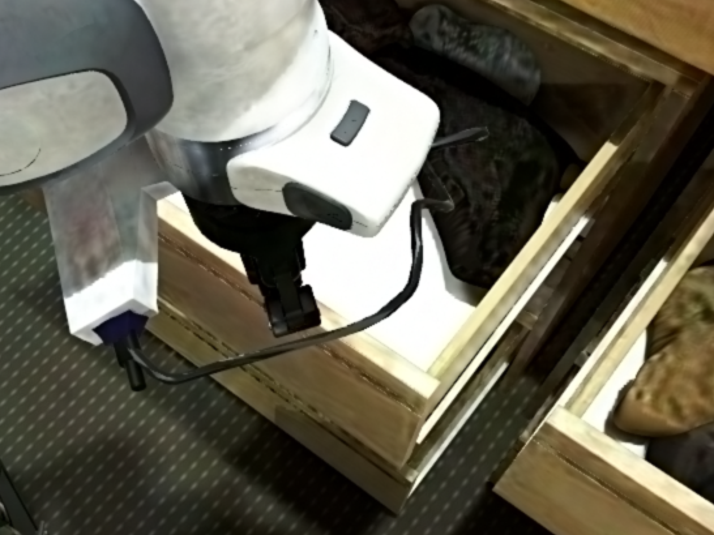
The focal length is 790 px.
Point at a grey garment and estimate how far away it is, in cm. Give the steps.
Pixel: (499, 47)
Endpoints: (415, 13), (540, 79)
Size in the image = √((540 − 415)² + (79 − 13)²) = 141 px
True size ≈ 15.7 cm
Distance = focal length × true size ÷ size in the image = 790 × 15.7 ÷ 141 = 88.0 cm
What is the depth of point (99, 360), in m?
1.49
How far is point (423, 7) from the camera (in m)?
0.91
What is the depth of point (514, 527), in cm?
132.0
